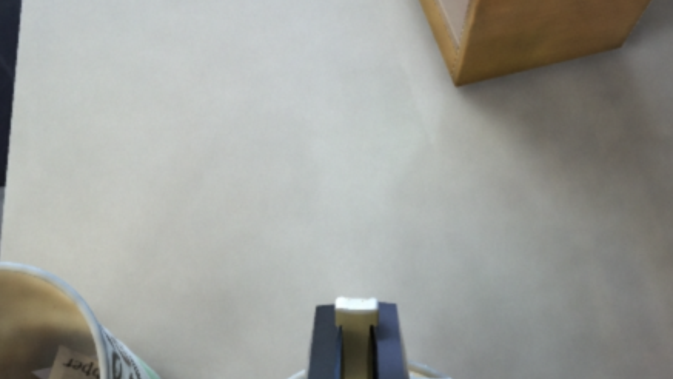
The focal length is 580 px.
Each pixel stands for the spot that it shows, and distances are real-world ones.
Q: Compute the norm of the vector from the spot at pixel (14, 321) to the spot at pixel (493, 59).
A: 10.6 in
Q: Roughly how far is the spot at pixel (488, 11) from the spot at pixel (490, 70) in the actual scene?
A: 2.2 in
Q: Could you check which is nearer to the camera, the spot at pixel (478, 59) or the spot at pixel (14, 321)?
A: The spot at pixel (14, 321)
